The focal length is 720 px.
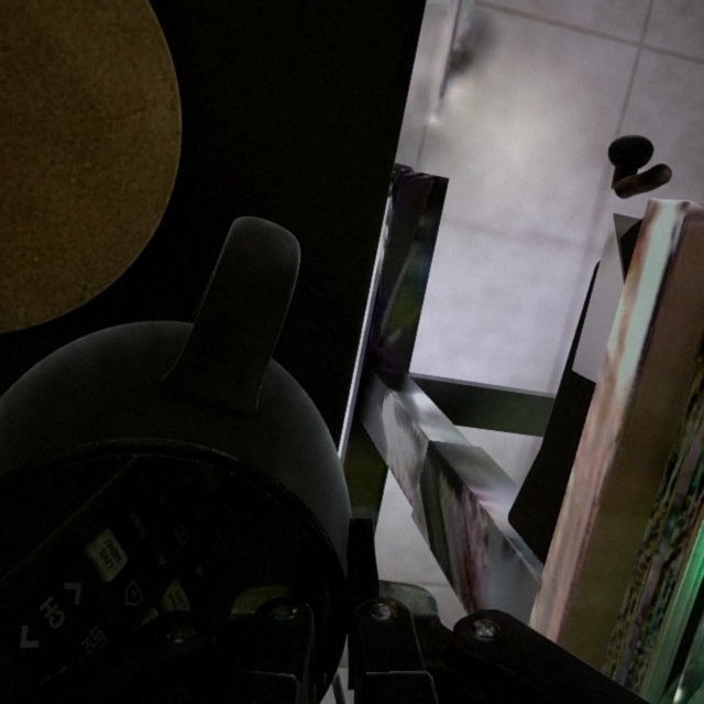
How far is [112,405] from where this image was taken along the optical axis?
150 mm

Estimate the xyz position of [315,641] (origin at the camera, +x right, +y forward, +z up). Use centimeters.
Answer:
(-0.8, 14.7, -5.9)

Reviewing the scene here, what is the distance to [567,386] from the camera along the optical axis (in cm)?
51.5

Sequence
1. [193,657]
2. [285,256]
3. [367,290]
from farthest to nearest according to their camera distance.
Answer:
[367,290], [285,256], [193,657]

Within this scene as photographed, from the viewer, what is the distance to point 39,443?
14.2 centimetres

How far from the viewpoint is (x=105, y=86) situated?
292 mm

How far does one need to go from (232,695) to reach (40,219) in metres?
0.246

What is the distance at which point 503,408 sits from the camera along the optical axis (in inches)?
42.50

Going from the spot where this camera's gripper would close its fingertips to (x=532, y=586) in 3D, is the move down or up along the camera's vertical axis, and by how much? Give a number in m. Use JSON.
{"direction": "down", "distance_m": 0.111}

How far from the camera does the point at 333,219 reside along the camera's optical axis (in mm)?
334

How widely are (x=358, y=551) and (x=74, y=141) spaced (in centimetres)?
21.9

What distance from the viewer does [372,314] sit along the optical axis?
100.1cm

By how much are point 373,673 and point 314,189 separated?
24.9 cm

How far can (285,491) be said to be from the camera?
0.147 m

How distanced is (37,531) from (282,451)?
11.2cm

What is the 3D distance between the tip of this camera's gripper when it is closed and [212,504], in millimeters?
39

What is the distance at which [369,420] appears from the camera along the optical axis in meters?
0.980

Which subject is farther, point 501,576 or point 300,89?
point 501,576

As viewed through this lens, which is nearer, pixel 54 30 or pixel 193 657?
pixel 193 657

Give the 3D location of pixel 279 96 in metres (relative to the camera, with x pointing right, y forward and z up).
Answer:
(-0.032, 0.316, 0.112)

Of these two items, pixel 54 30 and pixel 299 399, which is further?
pixel 54 30

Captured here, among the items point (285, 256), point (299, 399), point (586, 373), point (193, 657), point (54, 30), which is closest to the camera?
point (193, 657)

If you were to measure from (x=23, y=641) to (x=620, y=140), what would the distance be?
1.556ft

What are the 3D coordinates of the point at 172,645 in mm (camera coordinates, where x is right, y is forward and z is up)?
(-32, 128, -52)

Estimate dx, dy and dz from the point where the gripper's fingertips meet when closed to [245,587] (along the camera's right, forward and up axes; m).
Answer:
(-0.031, 0.053, -0.026)

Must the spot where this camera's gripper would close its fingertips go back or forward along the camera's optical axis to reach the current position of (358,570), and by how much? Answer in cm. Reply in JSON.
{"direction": "back", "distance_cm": 2.7}

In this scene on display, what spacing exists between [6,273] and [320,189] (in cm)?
14.0
